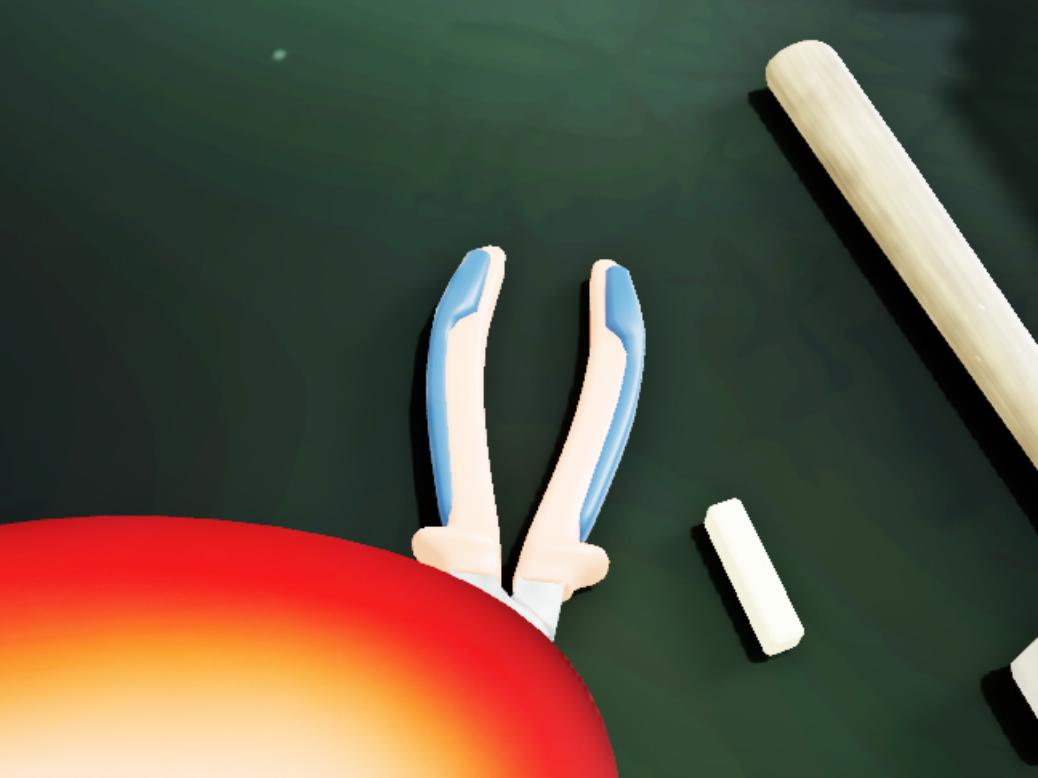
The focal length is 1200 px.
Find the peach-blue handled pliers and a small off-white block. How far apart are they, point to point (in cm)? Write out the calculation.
Peach-blue handled pliers: pixel (604, 407), depth ≈ 32.1 cm
Small off-white block: pixel (744, 549), depth ≈ 30.4 cm
Offset in the image plane ≈ 5.0 cm
Depth offset = 32.1 − 30.4 = 1.7 cm
Distance = √(offset in the image plane² + depth offset²) = √(5.0² + 1.7²) = 5.3 cm
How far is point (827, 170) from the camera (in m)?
0.39
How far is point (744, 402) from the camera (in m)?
0.34
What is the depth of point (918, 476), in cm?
33.3
